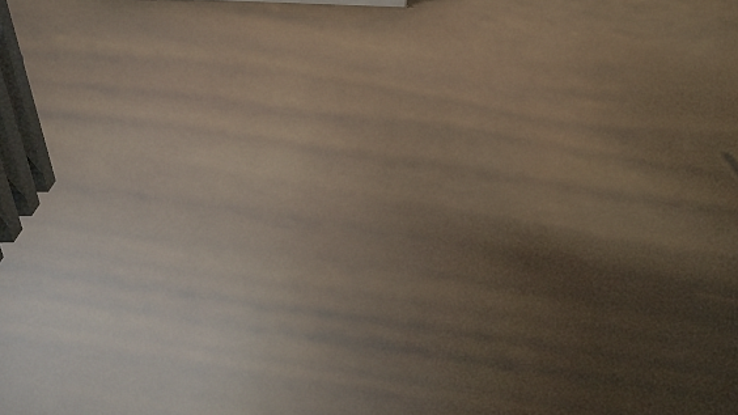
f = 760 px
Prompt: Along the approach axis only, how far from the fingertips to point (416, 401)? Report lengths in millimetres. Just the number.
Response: 38

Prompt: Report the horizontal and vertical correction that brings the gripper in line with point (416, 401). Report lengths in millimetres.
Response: right: 3, down: 89

